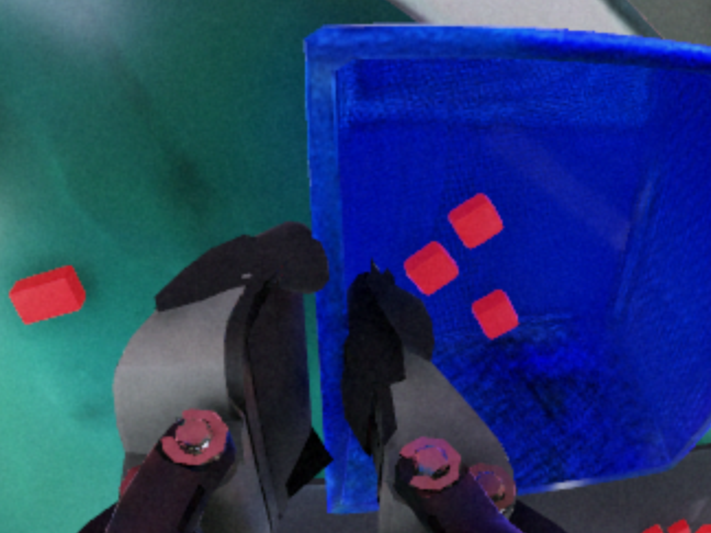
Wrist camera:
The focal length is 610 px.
**Judge whether the point at (681,444) lies more than 24 centimeters away from the camera.**
Nope

**distance camera the point at (481,413)
Answer in centimetres.**
18.0 centimeters

**From the camera, how far is the point at (608,417), in centimetres?**
18.0 centimeters

